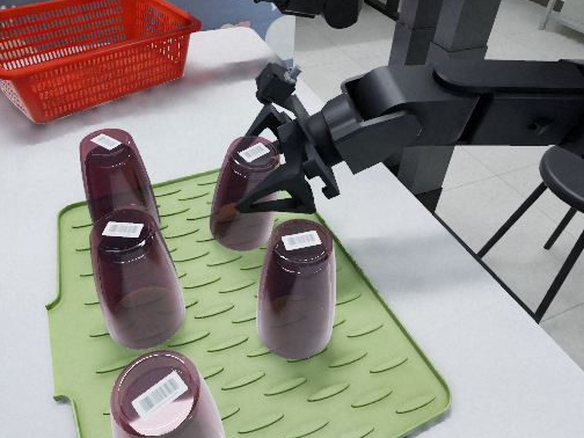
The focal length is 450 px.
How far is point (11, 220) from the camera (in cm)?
55.5
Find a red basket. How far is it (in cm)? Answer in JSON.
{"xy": [27, 89], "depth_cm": 65.8}
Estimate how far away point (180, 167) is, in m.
0.648
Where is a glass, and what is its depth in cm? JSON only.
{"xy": [235, 182], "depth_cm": 45.1}
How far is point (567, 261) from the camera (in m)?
1.172
